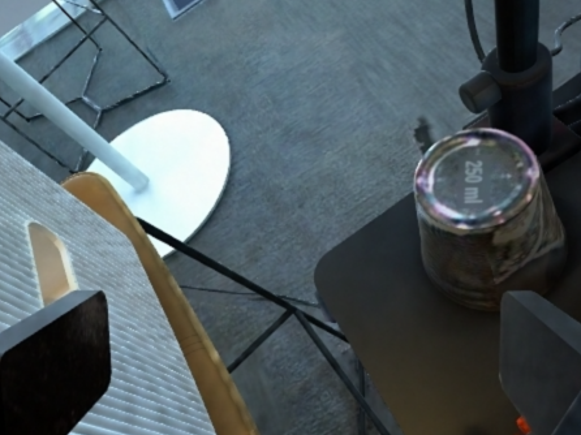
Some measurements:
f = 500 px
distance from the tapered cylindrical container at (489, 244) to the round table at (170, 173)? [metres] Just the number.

1.451

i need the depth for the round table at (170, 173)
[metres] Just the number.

1.585

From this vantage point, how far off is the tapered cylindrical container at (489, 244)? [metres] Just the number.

0.214

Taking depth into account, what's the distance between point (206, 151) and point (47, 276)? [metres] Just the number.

1.177

